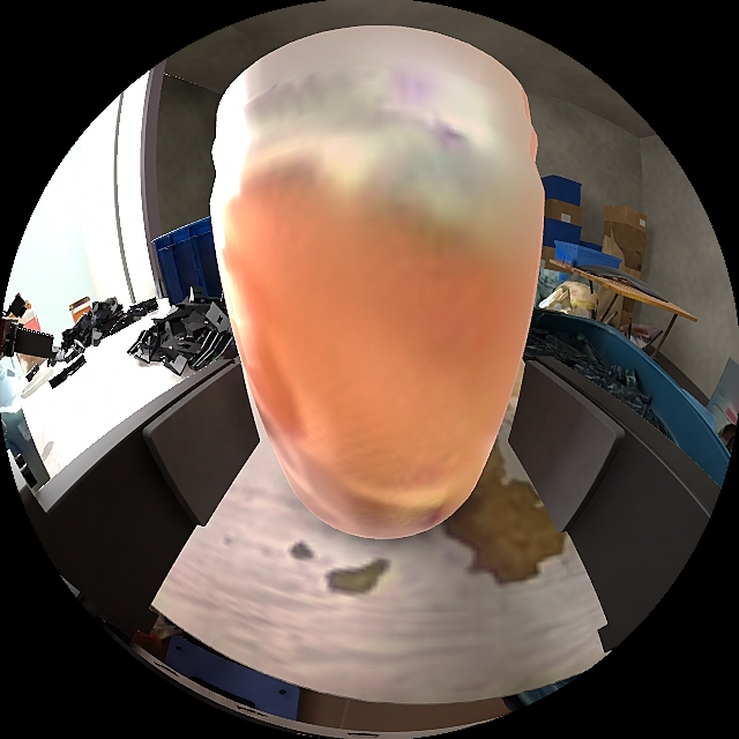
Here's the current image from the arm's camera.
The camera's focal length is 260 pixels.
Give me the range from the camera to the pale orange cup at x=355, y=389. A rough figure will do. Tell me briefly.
Around 0.04 m.

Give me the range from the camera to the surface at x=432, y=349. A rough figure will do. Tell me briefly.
The surface at x=432, y=349 sits about 0.03 m away.

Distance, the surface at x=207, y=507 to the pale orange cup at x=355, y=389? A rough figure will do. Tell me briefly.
Looks like 0.05 m.

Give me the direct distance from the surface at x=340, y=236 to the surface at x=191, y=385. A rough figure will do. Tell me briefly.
Approximately 0.05 m.

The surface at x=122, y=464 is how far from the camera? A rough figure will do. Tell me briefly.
The depth is 0.03 m.

